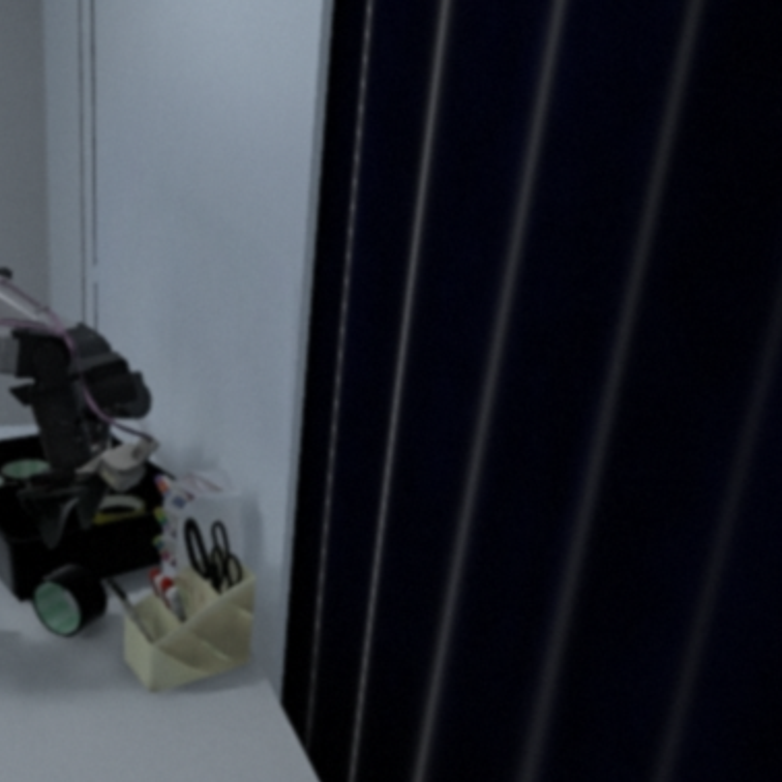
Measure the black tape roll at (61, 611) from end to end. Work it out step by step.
Physical span: about 10.1 cm
Edges: (37, 617), (103, 584)
Span in pixels = sqrt((103 - 37)^2 + (617 - 584)^2) = 74 px
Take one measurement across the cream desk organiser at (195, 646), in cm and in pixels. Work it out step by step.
Physical span: about 17.6 cm
Edges: (124, 644), (254, 603)
Span in pixels = sqrt((254 - 124)^2 + (644 - 603)^2) = 136 px
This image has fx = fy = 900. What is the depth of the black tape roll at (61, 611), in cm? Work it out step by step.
Distance from the camera = focal length * physical span / span in pixels = 900 * 10.1 / 74 = 122.8 cm
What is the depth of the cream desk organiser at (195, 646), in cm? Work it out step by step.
Distance from the camera = focal length * physical span / span in pixels = 900 * 17.6 / 136 = 116.5 cm
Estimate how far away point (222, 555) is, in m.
1.211
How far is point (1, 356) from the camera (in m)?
1.070
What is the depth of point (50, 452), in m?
1.144
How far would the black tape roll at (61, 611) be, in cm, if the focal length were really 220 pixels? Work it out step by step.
Distance from the camera = focal length * physical span / span in pixels = 220 * 10.1 / 74 = 30.0 cm
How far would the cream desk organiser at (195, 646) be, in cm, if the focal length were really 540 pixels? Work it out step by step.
Distance from the camera = focal length * physical span / span in pixels = 540 * 17.6 / 136 = 69.9 cm
